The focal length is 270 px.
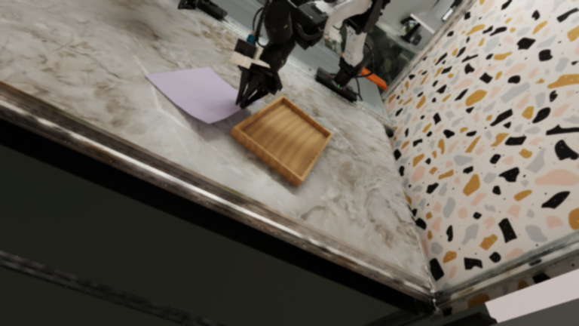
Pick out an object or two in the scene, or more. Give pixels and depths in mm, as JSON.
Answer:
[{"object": "wooden tray", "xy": [271, 161], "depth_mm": 588}]

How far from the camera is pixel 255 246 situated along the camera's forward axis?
1.747 feet

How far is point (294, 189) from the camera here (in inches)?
23.17

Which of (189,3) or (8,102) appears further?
(189,3)

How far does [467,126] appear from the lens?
0.839 m

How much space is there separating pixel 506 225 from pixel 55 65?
3.132ft

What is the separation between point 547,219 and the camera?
0.531 metres

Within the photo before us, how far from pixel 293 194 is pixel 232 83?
37.5 cm

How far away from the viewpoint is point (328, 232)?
0.555 m

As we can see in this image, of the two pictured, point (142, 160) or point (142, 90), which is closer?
point (142, 160)

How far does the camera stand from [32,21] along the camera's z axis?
1.723 ft

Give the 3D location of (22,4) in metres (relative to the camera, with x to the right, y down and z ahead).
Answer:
(-0.534, -0.316, 0.542)

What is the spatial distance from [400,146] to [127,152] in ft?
3.161

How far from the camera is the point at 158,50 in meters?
0.674

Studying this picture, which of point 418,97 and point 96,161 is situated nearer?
point 96,161

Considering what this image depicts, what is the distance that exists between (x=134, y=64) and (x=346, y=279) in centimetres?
66.2

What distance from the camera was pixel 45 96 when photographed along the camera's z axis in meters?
0.434

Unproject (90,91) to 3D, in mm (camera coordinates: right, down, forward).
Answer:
(-356, -128, 485)
